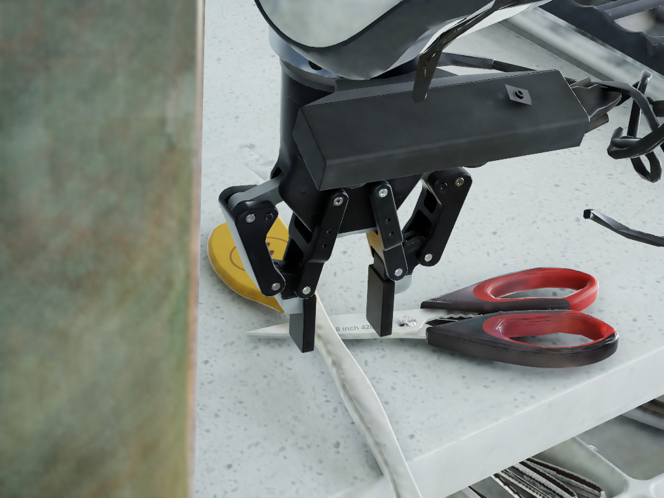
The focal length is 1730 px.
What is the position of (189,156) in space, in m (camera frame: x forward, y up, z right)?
(0.448, 0.024, -0.037)

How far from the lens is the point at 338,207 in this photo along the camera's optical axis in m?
0.91

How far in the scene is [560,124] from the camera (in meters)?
0.83

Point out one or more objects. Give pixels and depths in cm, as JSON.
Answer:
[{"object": "red handled scissors", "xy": [533, 316], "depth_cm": 103.0}]

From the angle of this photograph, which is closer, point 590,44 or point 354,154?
point 354,154

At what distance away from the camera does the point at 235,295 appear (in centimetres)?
106.3

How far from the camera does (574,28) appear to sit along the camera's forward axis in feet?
4.88

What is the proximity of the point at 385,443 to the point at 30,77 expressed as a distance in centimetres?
56.0

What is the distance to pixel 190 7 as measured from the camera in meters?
0.42

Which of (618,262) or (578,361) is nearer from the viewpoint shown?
(578,361)

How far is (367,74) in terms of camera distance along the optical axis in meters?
0.72

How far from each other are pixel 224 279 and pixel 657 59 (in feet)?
1.38

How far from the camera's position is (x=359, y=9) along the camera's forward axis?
692 mm

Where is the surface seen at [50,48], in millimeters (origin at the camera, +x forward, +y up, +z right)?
(397, 46, -65)

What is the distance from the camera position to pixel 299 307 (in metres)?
0.95

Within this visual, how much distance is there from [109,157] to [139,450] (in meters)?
0.10

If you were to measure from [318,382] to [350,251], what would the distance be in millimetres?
142

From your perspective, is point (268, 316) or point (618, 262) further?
point (618, 262)
